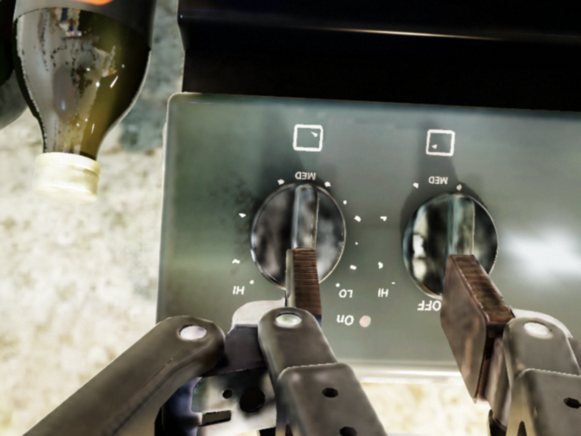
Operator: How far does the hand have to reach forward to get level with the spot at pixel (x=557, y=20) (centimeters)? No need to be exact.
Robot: 23 centimeters
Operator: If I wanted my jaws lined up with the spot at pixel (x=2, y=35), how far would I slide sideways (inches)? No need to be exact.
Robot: left 7 inches
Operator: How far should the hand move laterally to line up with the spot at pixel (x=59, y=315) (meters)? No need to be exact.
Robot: left 0.17 meters
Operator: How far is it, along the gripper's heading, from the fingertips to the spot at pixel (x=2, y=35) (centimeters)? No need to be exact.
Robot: 22 centimeters
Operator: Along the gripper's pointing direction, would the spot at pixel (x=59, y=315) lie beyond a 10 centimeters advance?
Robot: yes
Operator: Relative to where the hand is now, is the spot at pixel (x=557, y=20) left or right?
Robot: right
